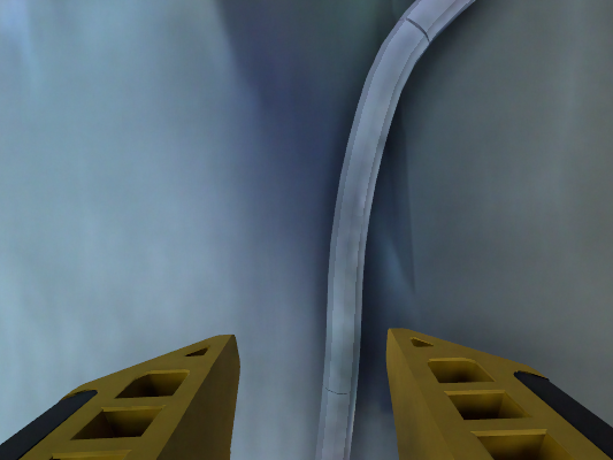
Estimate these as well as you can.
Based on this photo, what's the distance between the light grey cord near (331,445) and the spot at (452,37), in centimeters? About 14.3 centimetres.
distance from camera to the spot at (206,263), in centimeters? The camera is 13.3 centimetres from the spot at (206,263).
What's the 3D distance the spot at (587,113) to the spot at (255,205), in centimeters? ~11.5 centimetres
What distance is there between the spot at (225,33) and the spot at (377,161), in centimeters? I get 7.9 centimetres.
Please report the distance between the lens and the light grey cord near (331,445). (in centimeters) The camera is 11.0 centimetres from the light grey cord near (331,445).
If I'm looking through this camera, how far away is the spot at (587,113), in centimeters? Around 9.9 centimetres.
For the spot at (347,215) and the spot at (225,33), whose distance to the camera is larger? I'd go with the spot at (225,33).
